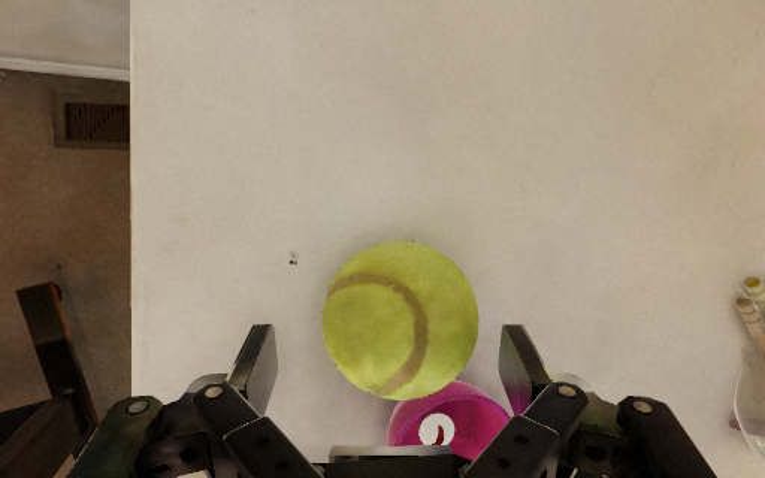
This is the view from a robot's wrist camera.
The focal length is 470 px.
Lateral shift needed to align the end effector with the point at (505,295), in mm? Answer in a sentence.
The TCP must translate sideways to align with the point at (505,295), by 59 mm to the right.
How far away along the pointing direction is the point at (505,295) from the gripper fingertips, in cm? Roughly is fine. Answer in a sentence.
Depth-wise, along the approach, the point at (505,295) lies in front of the fingers by 5 cm.
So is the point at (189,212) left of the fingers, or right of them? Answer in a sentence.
Aligning the TCP with the point at (189,212) requires a shift to the left.
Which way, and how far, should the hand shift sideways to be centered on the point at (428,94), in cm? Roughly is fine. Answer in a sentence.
Measured left/right from the fingertips, the point at (428,94) sits 2 cm to the right.
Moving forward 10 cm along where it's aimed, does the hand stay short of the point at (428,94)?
no
